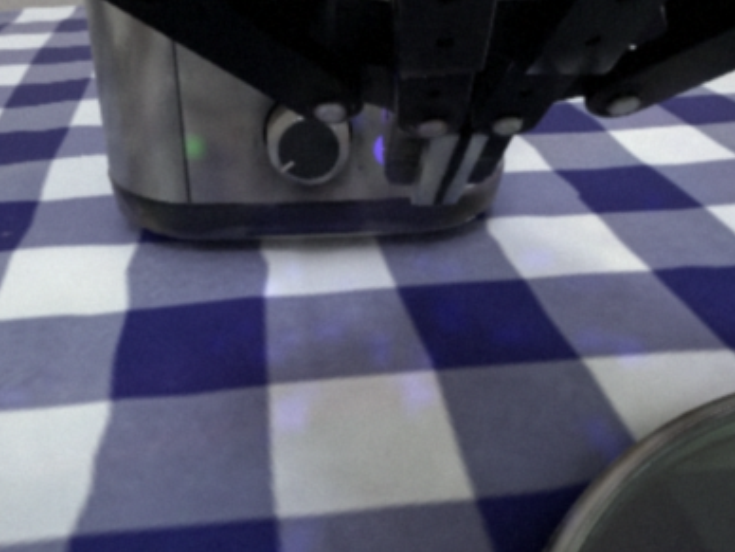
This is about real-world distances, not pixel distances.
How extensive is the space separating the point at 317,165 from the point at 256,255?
0.05 m

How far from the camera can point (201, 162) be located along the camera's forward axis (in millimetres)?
222

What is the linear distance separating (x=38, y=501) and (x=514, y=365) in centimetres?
12.5

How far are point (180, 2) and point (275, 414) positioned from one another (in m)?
0.12

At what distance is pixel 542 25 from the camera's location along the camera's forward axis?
94mm

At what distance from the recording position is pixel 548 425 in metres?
0.18

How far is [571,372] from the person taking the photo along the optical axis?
195 mm

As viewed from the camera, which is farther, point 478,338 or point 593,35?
point 478,338

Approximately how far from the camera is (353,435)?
173 millimetres

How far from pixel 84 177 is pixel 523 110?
228 millimetres

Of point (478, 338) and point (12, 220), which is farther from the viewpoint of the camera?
point (12, 220)

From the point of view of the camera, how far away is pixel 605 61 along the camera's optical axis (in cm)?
9.9

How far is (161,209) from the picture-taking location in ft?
0.76

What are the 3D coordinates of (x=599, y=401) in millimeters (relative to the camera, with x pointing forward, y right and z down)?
(186, 60, 32)

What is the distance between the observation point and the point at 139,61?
0.21m

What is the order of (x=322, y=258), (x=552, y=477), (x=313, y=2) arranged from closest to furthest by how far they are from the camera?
(x=313, y=2)
(x=552, y=477)
(x=322, y=258)

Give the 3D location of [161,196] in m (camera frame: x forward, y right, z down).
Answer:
(0.229, -0.070, -0.027)

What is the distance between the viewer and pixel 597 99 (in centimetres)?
11.7

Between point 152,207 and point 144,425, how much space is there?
3.41 inches

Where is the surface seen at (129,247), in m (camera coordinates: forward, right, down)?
(0.243, -0.085, -0.010)

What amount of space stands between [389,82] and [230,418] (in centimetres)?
9.9

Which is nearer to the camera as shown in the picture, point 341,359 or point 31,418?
point 31,418

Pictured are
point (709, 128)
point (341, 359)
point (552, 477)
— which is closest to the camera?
point (552, 477)
